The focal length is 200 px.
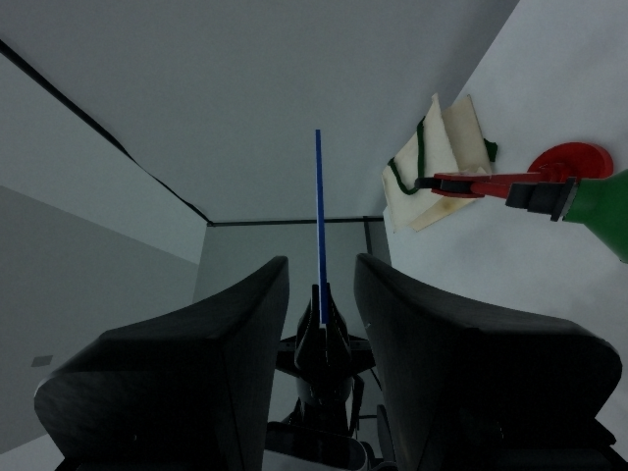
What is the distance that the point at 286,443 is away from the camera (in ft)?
0.52

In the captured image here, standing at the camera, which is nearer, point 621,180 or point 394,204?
point 621,180

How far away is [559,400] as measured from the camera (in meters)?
0.03

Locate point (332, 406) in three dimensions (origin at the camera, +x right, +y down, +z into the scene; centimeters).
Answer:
(1.9, 17.6, 20.3)

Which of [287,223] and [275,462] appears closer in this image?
[275,462]

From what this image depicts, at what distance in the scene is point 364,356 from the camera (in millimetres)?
210

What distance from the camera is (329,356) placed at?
18.5cm

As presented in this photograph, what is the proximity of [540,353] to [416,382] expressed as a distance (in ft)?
0.07

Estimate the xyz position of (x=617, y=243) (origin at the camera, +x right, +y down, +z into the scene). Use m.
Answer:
(0.194, 0.005, 0.127)

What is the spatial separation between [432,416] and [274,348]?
48 mm

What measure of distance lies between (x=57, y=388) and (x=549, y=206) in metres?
0.25

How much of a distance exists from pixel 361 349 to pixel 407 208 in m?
0.46

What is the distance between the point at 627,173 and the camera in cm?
12.4

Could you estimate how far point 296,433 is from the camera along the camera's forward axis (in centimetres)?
16.7

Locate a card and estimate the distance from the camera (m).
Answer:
(320, 209), 0.123 m

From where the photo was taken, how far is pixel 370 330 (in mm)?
76

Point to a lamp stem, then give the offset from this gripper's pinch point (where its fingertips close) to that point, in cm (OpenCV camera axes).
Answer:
(556,201), offset (17.5, -4.3, 4.7)

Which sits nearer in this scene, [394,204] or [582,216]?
[582,216]

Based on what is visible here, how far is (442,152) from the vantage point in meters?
0.42
